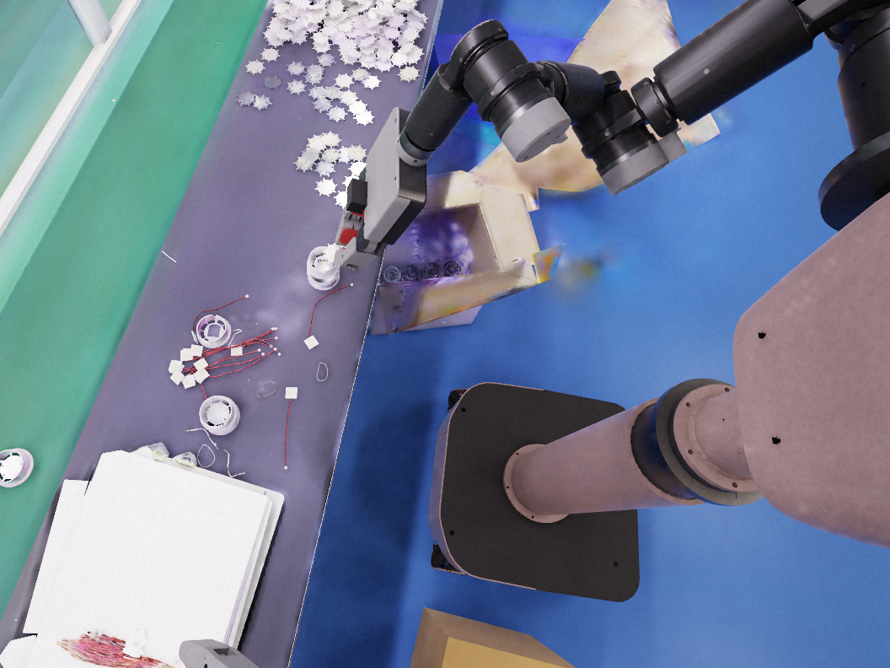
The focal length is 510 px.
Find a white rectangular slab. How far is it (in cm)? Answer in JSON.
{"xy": [123, 540], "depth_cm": 71.4}
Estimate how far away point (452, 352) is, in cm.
168.8
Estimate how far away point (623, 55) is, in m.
2.049
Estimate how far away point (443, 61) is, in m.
2.023
